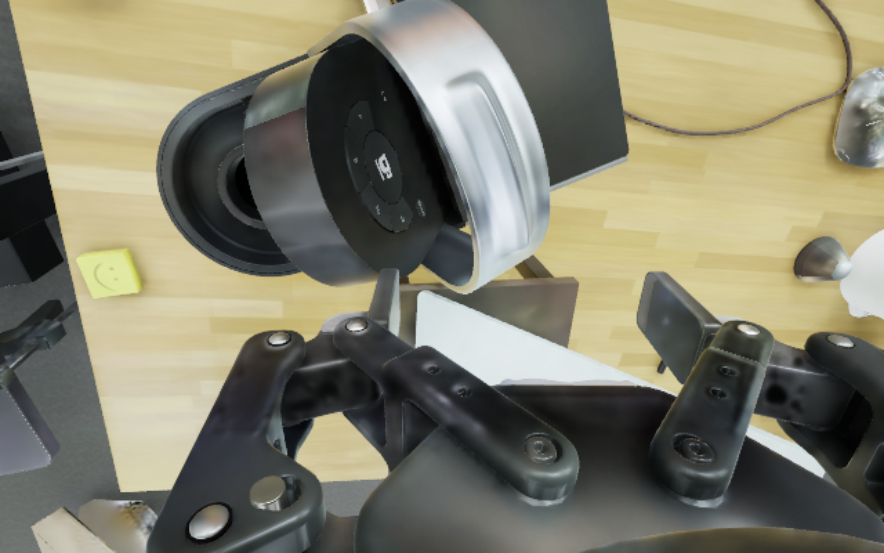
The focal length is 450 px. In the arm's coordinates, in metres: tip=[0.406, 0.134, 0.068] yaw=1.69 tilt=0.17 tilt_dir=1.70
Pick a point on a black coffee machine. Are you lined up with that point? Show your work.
Black coffee machine: at (303, 130)
Where the gripper would land: (506, 267)
Gap right in the picture ~ -0.076 m
Gap up in the picture ~ 0.050 m
Picture right, in the arm's axes = (cos(yaw), sin(yaw)) = (cos(1.69), sin(1.69)) = (-0.119, 0.993)
Picture up, in the arm's axes = (-sin(yaw), cos(yaw)) = (-0.993, -0.119)
Move = gap right * picture right + gap up * picture up = -0.076 * (-0.119, 0.993) + 0.050 * (-0.993, -0.119) = (-0.041, -0.081) m
Target = tip + move = (0.406, 0.134) + (-0.041, -0.081) = (0.365, 0.053) m
Length of the move = sqrt((-0.041)**2 + (-0.081)**2) = 0.091 m
Lined up (within 0.02 m)? 0.091 >= 0.02, so no
